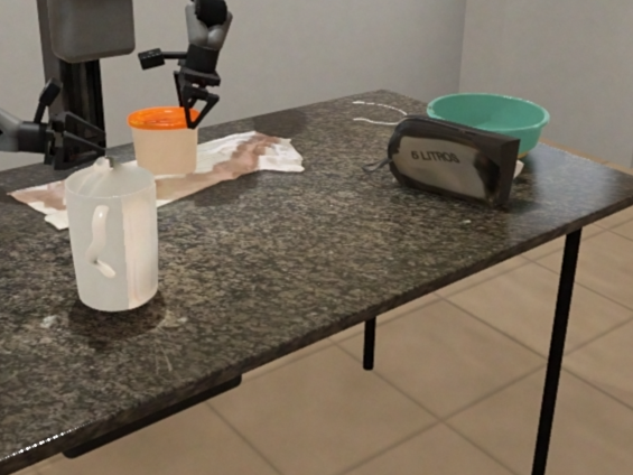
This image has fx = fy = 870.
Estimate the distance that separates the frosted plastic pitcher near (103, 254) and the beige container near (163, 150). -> Straight line: 0.42 metres.
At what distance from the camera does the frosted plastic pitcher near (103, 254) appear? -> It's about 1.21 metres away.
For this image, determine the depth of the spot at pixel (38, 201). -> I'd say 1.59 metres.
